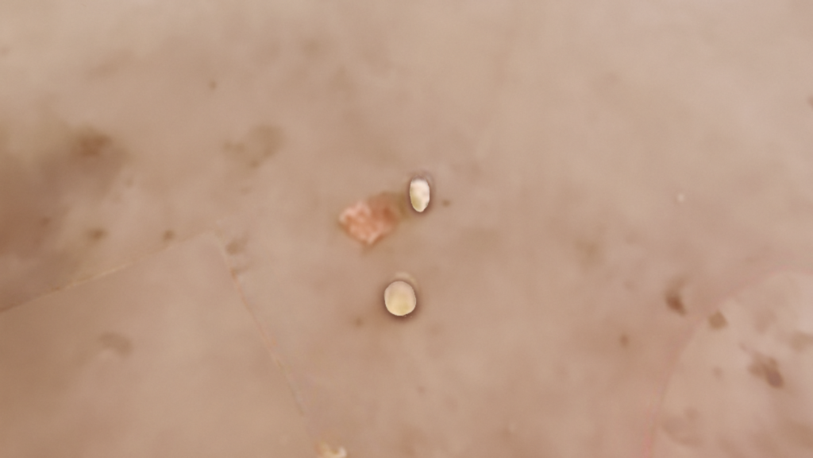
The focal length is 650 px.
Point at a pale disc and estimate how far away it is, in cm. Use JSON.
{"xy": [404, 296], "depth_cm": 71.6}
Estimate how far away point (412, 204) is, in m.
0.777
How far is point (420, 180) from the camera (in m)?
0.785
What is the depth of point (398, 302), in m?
0.712
